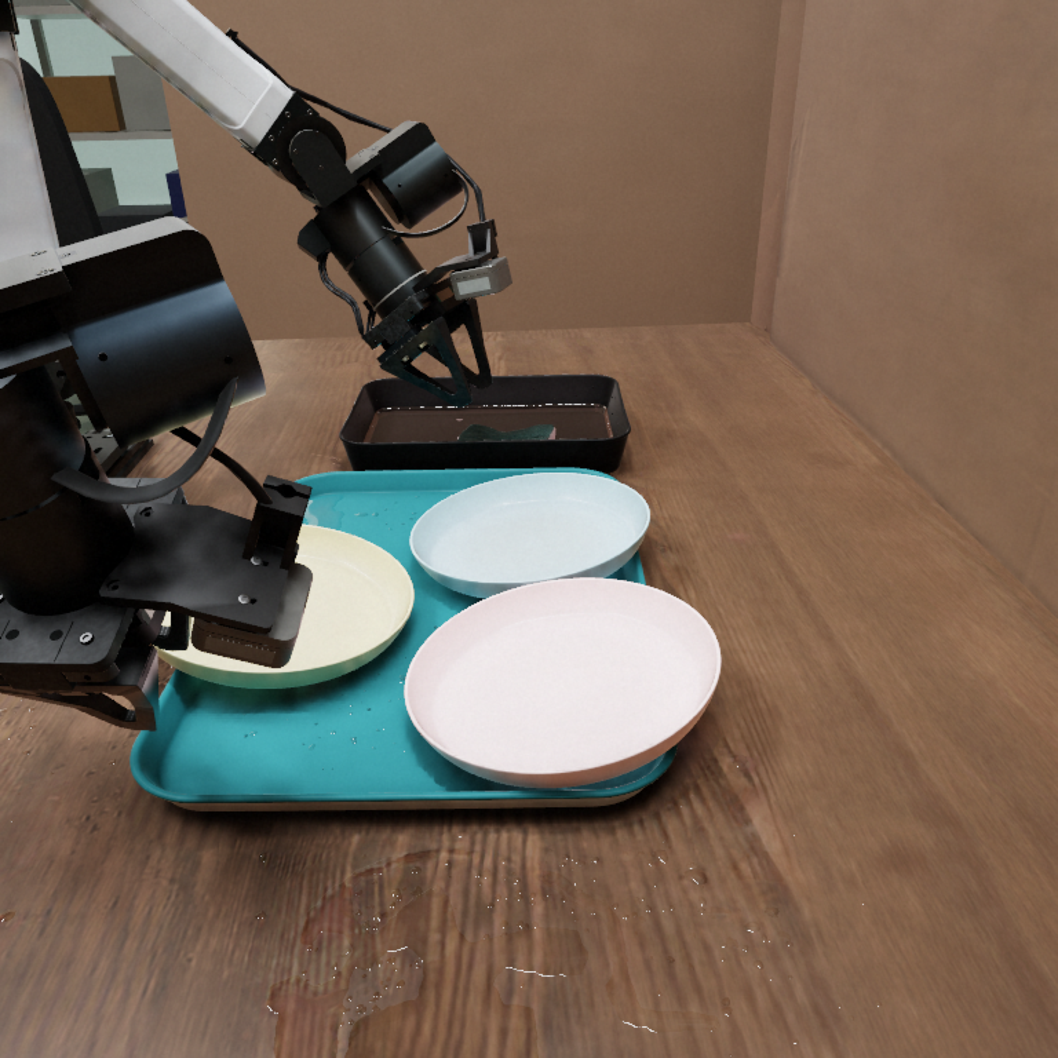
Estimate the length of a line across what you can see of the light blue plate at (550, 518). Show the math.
True size ≈ 18.5 cm
Edge pixels: (412, 552), (650, 511)
Size in the image = √((650 − 412)² + (552 − 511)²) = 242 px
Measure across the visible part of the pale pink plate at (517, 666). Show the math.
True size ≈ 18.2 cm
Edge pixels: (405, 683), (717, 683)
Size in the image = 717 − 405 = 312 px
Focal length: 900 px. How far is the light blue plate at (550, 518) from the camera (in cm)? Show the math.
Distance = focal length × true size ÷ size in the image = 900 × 18.5 ÷ 242 = 68.8 cm
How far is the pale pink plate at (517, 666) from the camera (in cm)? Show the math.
Distance = focal length × true size ÷ size in the image = 900 × 18.2 ÷ 312 = 52.5 cm
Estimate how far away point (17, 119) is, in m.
0.640
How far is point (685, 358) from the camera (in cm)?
115.7
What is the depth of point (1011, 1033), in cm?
35.8
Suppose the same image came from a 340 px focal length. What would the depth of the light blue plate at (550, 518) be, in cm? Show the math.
Distance = focal length × true size ÷ size in the image = 340 × 18.5 ÷ 242 = 26.0 cm
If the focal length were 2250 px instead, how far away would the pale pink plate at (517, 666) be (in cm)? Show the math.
Distance = focal length × true size ÷ size in the image = 2250 × 18.2 ÷ 312 = 131.2 cm
